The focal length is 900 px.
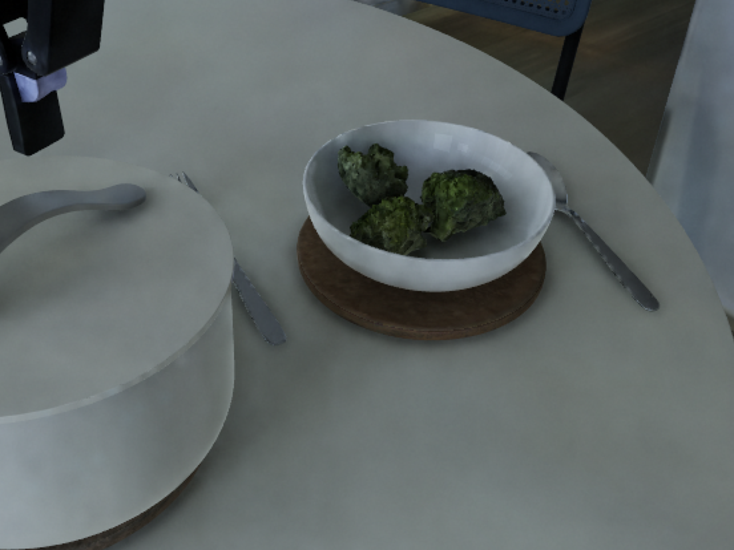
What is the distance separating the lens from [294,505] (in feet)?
1.634

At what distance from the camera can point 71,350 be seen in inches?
15.98

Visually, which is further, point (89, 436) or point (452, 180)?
point (452, 180)

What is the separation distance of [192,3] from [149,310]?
2.199 feet

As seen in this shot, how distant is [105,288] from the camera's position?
439mm

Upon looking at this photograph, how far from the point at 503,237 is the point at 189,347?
0.309 metres

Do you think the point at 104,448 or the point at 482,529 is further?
the point at 482,529

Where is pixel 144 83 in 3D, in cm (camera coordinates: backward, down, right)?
(-86.2, -18.1, -20.9)

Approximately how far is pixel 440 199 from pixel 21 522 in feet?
1.136

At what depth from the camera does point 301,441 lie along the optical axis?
0.533 m

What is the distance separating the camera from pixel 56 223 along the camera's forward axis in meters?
0.477

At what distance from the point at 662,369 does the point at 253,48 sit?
0.548 metres

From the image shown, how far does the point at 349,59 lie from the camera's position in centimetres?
92.7

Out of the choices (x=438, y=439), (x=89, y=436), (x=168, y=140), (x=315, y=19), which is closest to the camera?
(x=89, y=436)

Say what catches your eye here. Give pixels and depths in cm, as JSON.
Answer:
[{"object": "silver fork", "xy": [262, 310], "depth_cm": 61.4}, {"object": "silver spoon", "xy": [603, 250], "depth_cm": 68.2}, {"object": "small broccoli floret", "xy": [454, 198], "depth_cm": 62.9}]

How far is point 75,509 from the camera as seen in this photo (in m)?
0.424

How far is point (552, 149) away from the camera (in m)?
0.809

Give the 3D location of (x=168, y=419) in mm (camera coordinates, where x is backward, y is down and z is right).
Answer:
(-429, 68, -93)
